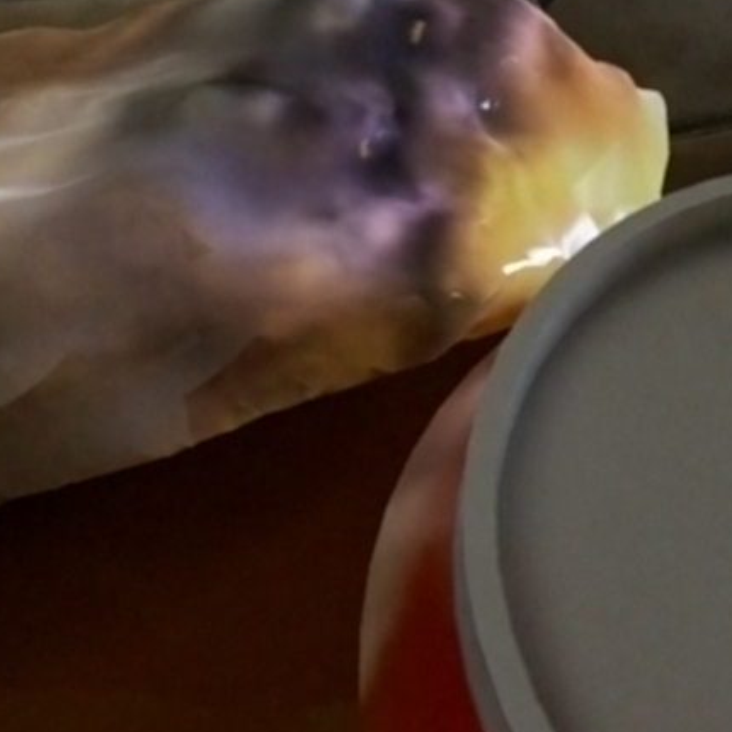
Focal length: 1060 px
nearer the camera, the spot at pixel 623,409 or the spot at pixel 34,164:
The spot at pixel 623,409.
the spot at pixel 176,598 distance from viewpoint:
18.5 centimeters.
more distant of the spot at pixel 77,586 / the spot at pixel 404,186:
The spot at pixel 77,586.
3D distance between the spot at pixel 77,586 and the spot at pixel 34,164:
7.5 centimeters.
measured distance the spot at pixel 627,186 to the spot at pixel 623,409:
12.0 centimeters.
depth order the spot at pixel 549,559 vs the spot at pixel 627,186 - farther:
The spot at pixel 627,186.
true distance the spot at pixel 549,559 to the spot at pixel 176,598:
13.4 centimeters.
